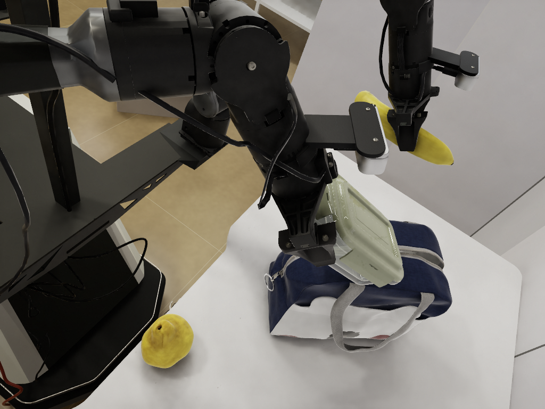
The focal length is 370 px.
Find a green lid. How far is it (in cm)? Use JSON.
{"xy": [370, 229], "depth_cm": 41.4}
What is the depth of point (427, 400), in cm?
61.7
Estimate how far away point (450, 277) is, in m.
0.806
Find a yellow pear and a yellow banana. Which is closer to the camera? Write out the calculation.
Yellow pear: pixel (156, 348), depth: about 49.3 cm
Yellow banana: pixel (443, 156), depth: about 58.4 cm
Depths: 49.3 < 58.4
Closer: yellow pear
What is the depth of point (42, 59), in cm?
21.2
